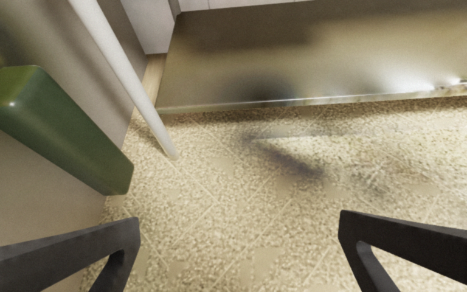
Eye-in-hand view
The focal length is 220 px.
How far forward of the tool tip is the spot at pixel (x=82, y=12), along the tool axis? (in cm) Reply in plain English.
The forward offset of the spot at pixel (x=82, y=12) from the gripper's fingertips along the tool axis is 31.6 centimetres.
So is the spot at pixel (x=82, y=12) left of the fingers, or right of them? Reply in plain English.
To reach the spot at pixel (x=82, y=12), the hand has to go left.
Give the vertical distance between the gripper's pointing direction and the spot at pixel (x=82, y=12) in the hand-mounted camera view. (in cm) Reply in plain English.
The vertical component of the spot at pixel (x=82, y=12)'s offset from the gripper axis, in the wrist image, is 19.4 centimetres up.
